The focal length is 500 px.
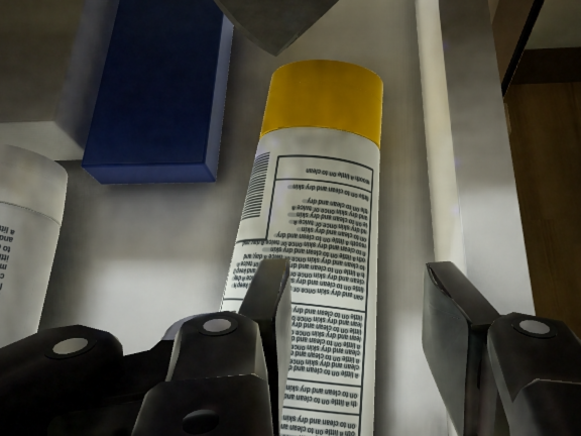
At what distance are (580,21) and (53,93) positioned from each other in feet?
3.140

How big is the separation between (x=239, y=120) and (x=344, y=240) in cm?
8.2

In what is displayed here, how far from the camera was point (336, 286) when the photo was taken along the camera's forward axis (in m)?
0.153

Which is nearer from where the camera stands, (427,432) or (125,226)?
(427,432)

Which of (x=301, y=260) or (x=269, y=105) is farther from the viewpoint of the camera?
(x=269, y=105)

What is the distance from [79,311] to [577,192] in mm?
957

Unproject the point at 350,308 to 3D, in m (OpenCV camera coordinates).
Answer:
(0.019, 0.028, 0.153)

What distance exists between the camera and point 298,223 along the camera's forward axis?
158mm

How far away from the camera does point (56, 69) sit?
7.69 inches

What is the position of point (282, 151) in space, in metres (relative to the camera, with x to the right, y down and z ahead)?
(-0.002, -0.022, 0.166)

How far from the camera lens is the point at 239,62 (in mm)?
223

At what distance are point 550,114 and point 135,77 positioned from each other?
987 mm

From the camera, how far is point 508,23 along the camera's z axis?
20.1 cm

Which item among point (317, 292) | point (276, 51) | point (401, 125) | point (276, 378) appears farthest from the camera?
point (401, 125)

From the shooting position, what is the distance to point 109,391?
0.217ft

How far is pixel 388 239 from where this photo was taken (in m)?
0.182

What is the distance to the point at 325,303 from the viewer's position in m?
0.152
